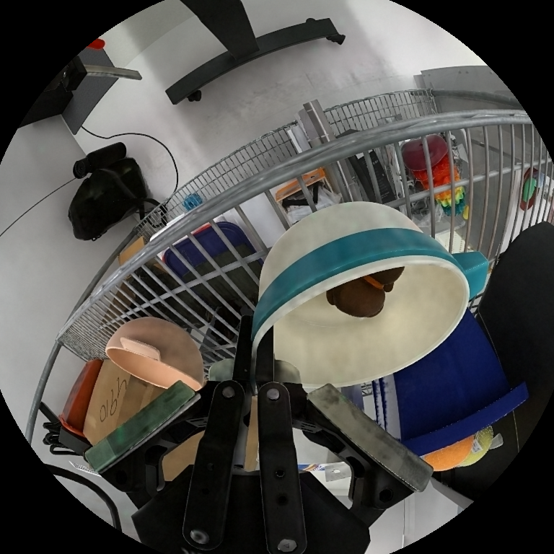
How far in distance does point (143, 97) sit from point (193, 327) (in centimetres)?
95.1

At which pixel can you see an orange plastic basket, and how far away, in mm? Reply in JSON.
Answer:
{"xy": [84, 381], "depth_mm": 297}

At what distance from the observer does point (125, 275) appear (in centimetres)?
14.7

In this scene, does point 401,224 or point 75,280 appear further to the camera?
point 75,280

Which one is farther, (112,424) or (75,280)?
(75,280)

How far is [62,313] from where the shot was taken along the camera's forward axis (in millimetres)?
432

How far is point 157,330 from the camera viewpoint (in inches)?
6.71

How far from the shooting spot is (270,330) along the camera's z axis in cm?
9.7

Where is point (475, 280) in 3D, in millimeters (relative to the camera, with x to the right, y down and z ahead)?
(102, 2, 71)

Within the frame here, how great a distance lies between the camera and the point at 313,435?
0.234 ft

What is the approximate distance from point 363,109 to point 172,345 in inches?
35.73

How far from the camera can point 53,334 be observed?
0.376 meters

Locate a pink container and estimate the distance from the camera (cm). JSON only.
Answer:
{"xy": [171, 353], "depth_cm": 16.2}

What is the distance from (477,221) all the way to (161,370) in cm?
97.2

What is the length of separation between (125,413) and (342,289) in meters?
0.328

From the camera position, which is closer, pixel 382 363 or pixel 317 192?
pixel 382 363

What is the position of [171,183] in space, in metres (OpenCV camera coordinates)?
(-0.476, -0.420, 0.778)

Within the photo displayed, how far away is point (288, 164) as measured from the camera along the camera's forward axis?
113 millimetres

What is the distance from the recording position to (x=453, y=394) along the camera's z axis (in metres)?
0.104
